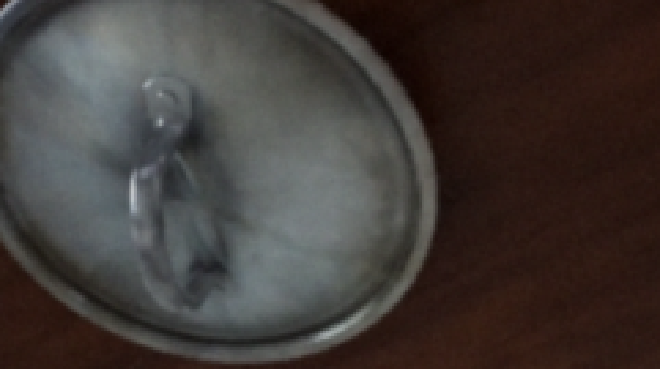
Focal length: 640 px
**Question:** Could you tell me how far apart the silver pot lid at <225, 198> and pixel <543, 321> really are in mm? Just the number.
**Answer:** 175

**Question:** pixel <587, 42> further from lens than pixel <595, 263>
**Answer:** No

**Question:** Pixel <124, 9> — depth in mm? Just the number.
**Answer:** 231

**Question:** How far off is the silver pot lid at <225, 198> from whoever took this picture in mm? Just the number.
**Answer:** 260

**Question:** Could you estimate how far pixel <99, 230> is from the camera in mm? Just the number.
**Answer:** 284

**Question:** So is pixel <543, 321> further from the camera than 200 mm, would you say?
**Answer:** Yes

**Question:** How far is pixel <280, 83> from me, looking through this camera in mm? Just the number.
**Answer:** 234

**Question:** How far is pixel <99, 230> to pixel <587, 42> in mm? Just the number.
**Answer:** 216

